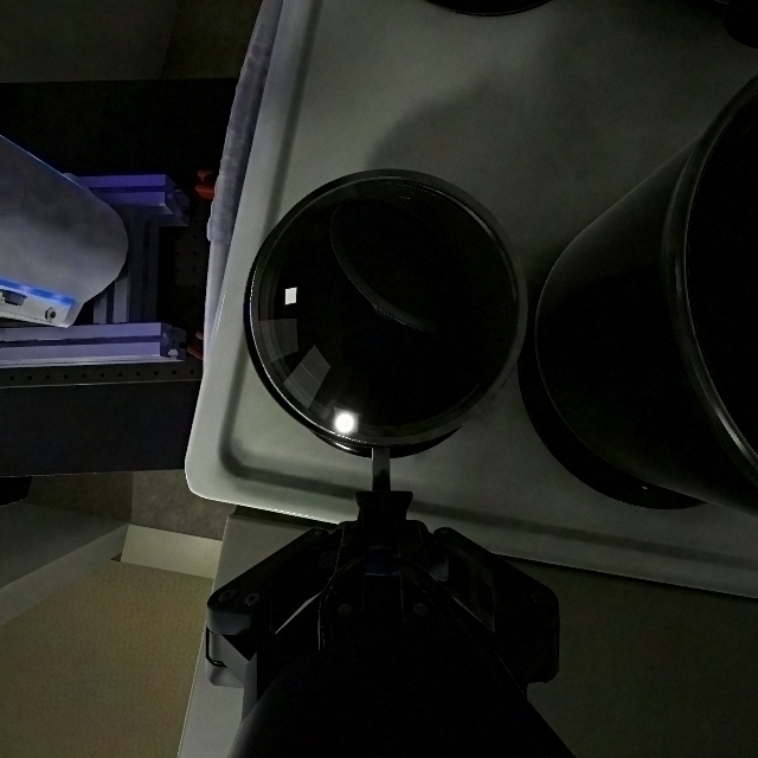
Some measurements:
In this image, the depth of the black pot at (630, 358) is roughly 4.9 inches.
The real width of the small round cookware at (372, 345) is roughly 5.9 inches.
